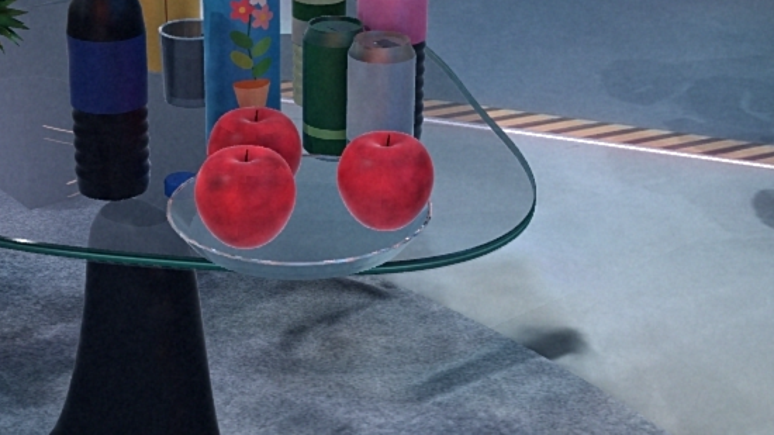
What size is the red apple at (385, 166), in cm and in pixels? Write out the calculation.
True size ≈ 7.9 cm
Endpoints: (385, 130), (385, 230)
Size in the image = 230 - 130 = 100 px
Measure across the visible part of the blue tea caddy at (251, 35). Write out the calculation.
True size ≈ 6.4 cm
Endpoints: (204, 35), (279, 35)
Size in the image = 279 - 204 = 75 px
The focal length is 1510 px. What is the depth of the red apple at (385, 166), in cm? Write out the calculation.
Distance from the camera = focal length × true size / size in the image = 1510 × 7.9 / 100 = 119.3 cm
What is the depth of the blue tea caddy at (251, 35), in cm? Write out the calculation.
Distance from the camera = focal length × true size / size in the image = 1510 × 6.4 / 75 = 128.9 cm
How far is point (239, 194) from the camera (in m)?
1.116
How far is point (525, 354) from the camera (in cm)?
179.5
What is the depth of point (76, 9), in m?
1.180
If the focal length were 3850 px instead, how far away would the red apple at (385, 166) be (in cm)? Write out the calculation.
Distance from the camera = focal length × true size / size in the image = 3850 × 7.9 / 100 = 304.1 cm
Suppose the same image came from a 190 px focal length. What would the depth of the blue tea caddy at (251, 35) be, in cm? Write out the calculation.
Distance from the camera = focal length × true size / size in the image = 190 × 6.4 / 75 = 16.2 cm
